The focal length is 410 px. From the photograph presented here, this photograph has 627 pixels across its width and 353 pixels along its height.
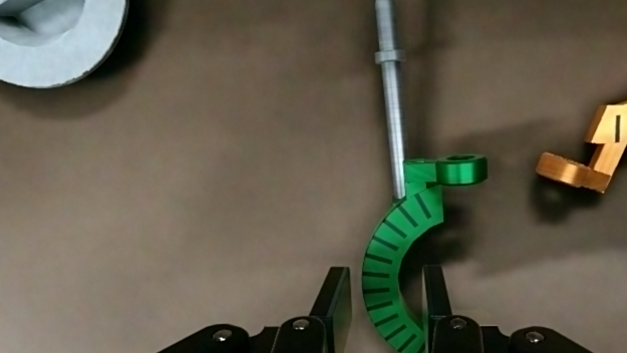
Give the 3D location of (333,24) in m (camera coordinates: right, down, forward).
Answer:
(0.011, -0.057, 0.173)

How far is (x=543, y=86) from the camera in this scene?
0.153 m

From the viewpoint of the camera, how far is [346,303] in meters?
0.137

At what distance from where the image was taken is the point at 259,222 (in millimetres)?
181

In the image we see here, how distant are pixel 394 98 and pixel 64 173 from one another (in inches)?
5.56

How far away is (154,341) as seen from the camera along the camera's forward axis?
192mm

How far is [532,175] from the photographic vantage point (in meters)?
0.153

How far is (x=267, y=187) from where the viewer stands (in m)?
0.180

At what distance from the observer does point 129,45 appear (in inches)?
7.58

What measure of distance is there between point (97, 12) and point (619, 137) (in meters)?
0.198

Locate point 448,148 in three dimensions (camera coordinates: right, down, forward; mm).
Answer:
(56, -10, 162)

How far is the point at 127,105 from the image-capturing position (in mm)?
193

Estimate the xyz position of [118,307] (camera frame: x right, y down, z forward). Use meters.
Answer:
(-0.080, 0.059, 0.196)

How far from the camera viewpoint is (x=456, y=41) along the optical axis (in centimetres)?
16.1
